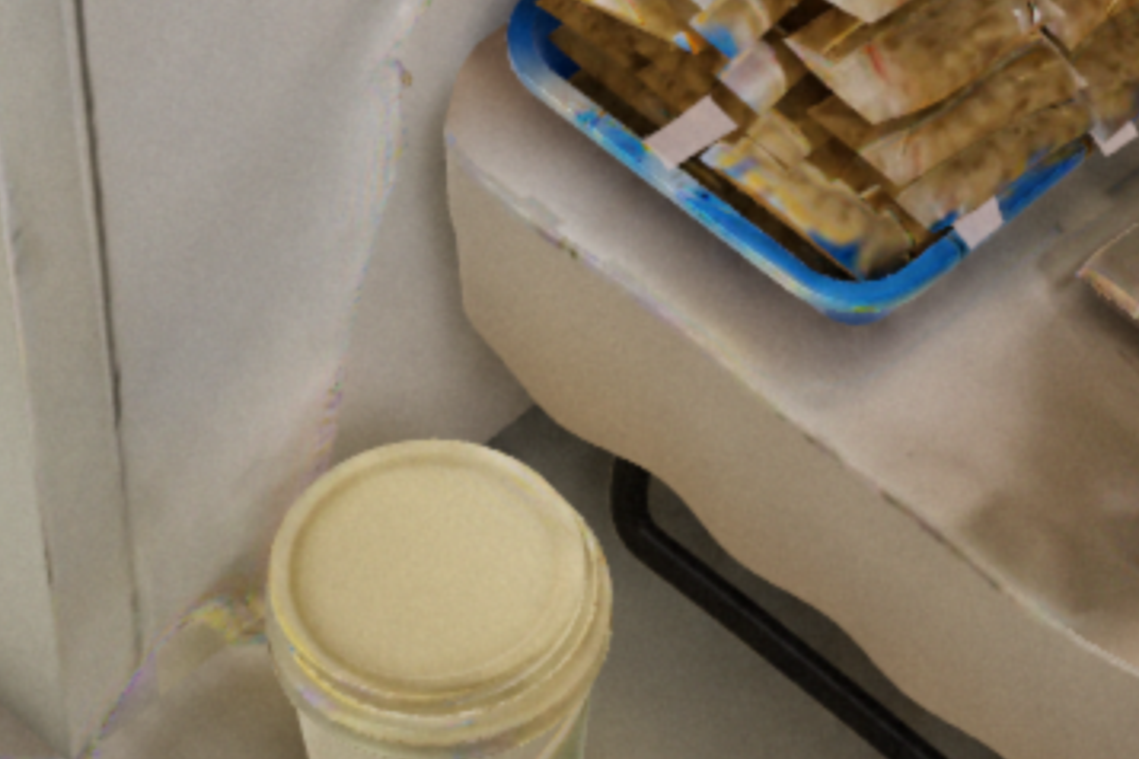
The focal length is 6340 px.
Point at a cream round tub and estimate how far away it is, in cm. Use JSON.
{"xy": [409, 530], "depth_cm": 236.7}
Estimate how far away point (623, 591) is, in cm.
251.1
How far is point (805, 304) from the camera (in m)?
2.302
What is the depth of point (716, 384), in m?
2.296
